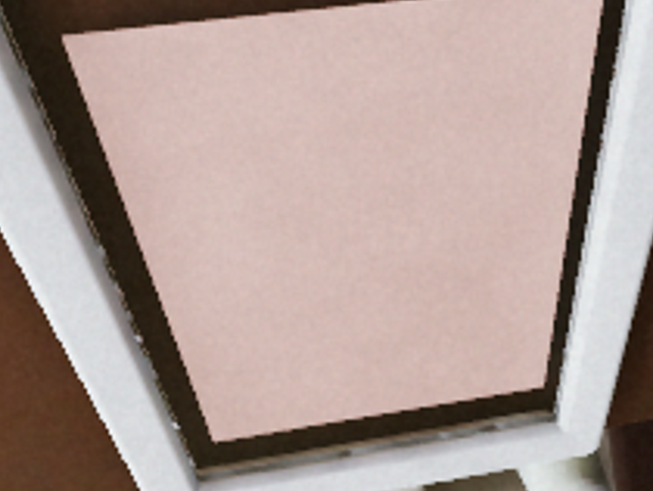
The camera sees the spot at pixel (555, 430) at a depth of 9 inches.
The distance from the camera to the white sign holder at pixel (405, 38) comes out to 6 inches.
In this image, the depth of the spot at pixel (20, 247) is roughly 6 inches.
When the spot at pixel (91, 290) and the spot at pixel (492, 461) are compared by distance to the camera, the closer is the spot at pixel (91, 290).
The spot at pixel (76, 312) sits 7 inches from the camera.
